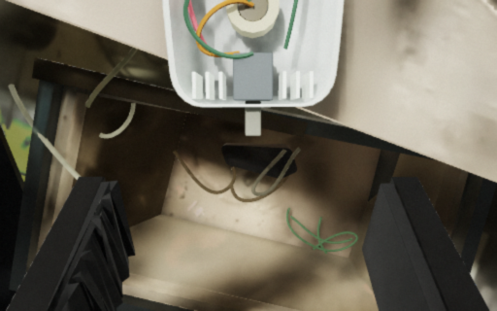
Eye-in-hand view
Within 2 centimeters, is the end effector aimed at the thin wire @ (186,9)? No.
Estimate how far the surface at (54,143) sits to the left or right of the gripper tips. Give it in centimetres. No need to be exact. Positive means right. -18
How much distance separates the camera from the thin wire @ (186,9)? Give it in centimetres. No need to be exact. 11
Determine if the end effector, advanced 36 centimeters along its pointing direction, would still be short of the surface at (341,304). No.
pointing line of jaws within 1.7 centimeters of the surface at (328,55) No.
How far is the surface at (54,143) from where the picture was taken? Give it in centimetres. No need to be exact. 37
